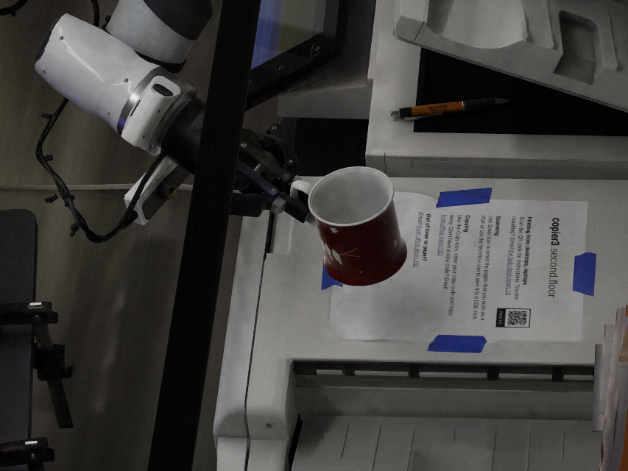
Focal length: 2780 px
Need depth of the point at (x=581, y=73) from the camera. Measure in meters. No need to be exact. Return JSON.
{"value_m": 3.1}
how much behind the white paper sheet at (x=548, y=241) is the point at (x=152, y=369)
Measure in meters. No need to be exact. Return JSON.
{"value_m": 1.2}
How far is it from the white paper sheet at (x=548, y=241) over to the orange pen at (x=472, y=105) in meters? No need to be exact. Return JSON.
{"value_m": 0.2}
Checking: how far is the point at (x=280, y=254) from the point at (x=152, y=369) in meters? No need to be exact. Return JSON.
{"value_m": 1.2}
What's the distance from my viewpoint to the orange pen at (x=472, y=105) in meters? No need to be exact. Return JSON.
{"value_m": 3.3}
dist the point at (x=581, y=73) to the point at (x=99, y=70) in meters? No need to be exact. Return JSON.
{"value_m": 0.5}
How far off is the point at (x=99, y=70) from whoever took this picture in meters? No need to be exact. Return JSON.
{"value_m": 3.0}
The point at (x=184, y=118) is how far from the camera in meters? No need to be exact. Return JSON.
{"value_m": 3.0}
